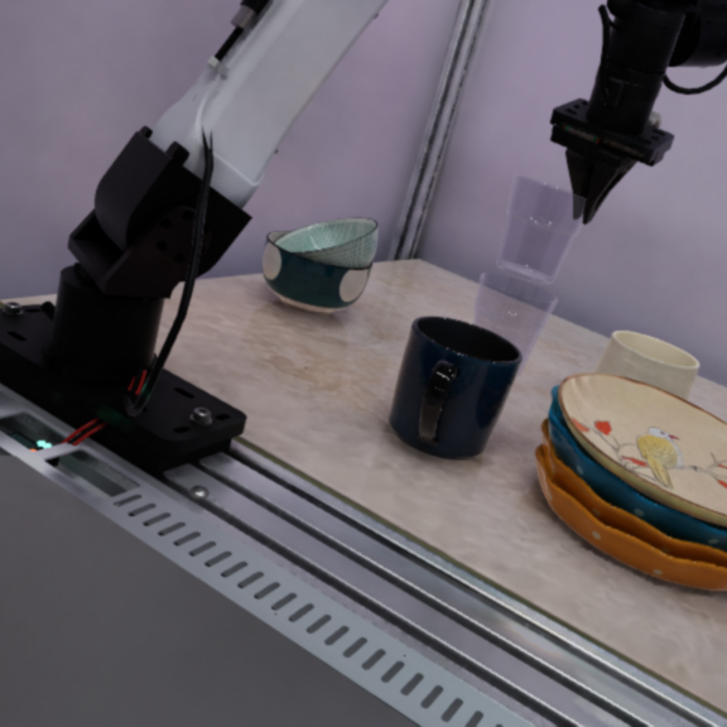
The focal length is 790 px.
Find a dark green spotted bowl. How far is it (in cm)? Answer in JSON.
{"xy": [327, 290], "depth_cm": 79.9}
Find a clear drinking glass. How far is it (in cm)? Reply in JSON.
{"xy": [549, 224], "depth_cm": 76.4}
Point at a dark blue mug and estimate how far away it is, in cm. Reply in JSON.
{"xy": [446, 366], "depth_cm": 55.8}
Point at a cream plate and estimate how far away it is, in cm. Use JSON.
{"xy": [682, 437], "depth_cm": 65.2}
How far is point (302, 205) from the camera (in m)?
1.036
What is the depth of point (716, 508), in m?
0.553
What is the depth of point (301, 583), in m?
0.416
